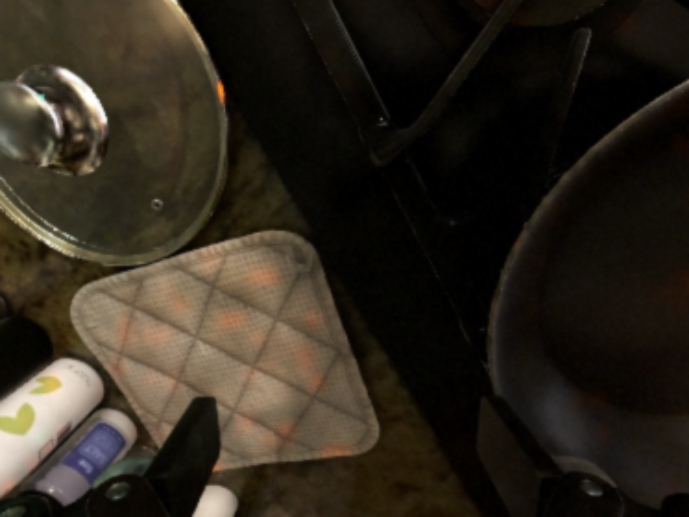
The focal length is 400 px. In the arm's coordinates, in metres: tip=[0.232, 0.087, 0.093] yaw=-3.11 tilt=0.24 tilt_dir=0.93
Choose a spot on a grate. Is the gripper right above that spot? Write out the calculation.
Grate: pixel (499, 218)
Spot straight below the gripper: (372, 264)
Error right in the image ≈ 0.069 m
Error up in the image ≈ 0.041 m
Image right, in the arm's axes = (cos(yaw), sin(yaw)) = (cos(-3.11), sin(-3.11)) = (-1.000, -0.032)
Image up, in the arm's axes = (-sin(yaw), cos(yaw)) = (0.032, -1.000)
Move = error right × image right + error up × image up = 0.069 × (-1.000, -0.032) + 0.041 × (0.032, -1.000) = (-0.068, -0.043) m
Target = tip + move = (0.232, 0.087) + (-0.068, -0.043) = (0.164, 0.044) m
Distance to move = √((-0.068)² + (-0.043)²) = 0.080 m
Lined up (within 0.02 m)? 0.080 ≥ 0.02, so no
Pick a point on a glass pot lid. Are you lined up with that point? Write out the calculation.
Glass pot lid: pixel (61, 24)
Spot straight below the gripper: (372, 264)
Error right in the image ≈ -0.170 m
Error up in the image ≈ 0.138 m
Image right, in the arm's axes = (cos(yaw), sin(yaw)) = (cos(-3.11), sin(-3.11)) = (-1.000, -0.032)
Image up, in the arm's axes = (-sin(yaw), cos(yaw)) = (0.032, -1.000)
Move = error right × image right + error up × image up = -0.170 × (-1.000, -0.032) + 0.138 × (0.032, -1.000) = (0.174, -0.133) m
Target = tip + move = (0.232, 0.087) + (0.174, -0.133) = (0.406, -0.046) m
Distance to move = √(0.174² + (-0.133)²) = 0.219 m
Lined up (within 0.02 m)? 0.219 ≥ 0.02, so no
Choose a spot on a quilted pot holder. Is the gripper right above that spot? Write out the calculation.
Quilted pot holder: pixel (300, 388)
Spot straight below the gripper: (372, 264)
Error right in the image ≈ -0.051 m
Error up in the image ≈ -0.104 m
Image right, in the arm's axes = (cos(yaw), sin(yaw)) = (cos(-3.11), sin(-3.11)) = (-1.000, -0.032)
Image up, in the arm's axes = (-sin(yaw), cos(yaw)) = (0.032, -1.000)
Move = error right × image right + error up × image up = -0.051 × (-1.000, -0.032) + (-0.104) × (0.032, -1.000) = (0.048, 0.106) m
Target = tip + move = (0.232, 0.087) + (0.048, 0.106) = (0.280, 0.193) m
Distance to move = √(0.048² + 0.106²) = 0.116 m
Lined up (within 0.02 m)? 0.116 ≥ 0.02, so no
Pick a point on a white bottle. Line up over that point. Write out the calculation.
White bottle: pixel (6, 447)
Spot straight below the gripper: (372, 264)
Error right in the image ≈ -0.233 m
Error up in the image ≈ -0.111 m
Image right, in the arm's axes = (cos(yaw), sin(yaw)) = (cos(-3.11), sin(-3.11)) = (-1.000, -0.032)
Image up, in the arm's axes = (-sin(yaw), cos(yaw)) = (0.032, -1.000)
Move = error right × image right + error up × image up = -0.233 × (-1.000, -0.032) + (-0.111) × (0.032, -1.000) = (0.229, 0.118) m
Target = tip + move = (0.232, 0.087) + (0.229, 0.118) = (0.461, 0.205) m
Distance to move = √(0.229² + 0.118²) = 0.258 m
Lined up already (within 0.02 m)? 0.258 ≥ 0.02, so no
